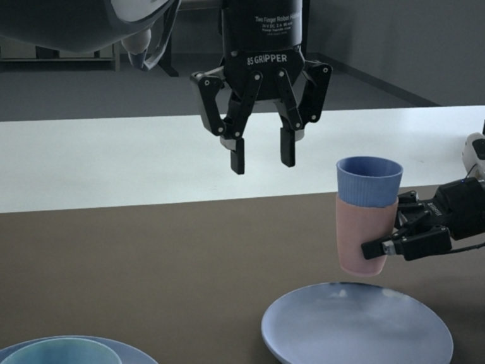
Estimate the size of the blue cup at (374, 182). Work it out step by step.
Physical size: about 7.7 cm
Edges: (337, 182), (400, 182)
Size in pixels = 400 - 337 = 63 px
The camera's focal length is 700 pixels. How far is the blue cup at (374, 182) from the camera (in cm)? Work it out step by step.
Distance from the camera = focal length * physical size / size in pixels = 700 * 7.7 / 63 = 85.6 cm
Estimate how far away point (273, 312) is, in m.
0.856
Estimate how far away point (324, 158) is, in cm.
152.9
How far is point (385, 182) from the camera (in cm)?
84.4
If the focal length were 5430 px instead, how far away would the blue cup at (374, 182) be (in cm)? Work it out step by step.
Distance from the camera = focal length * physical size / size in pixels = 5430 * 7.7 / 63 = 663.7 cm
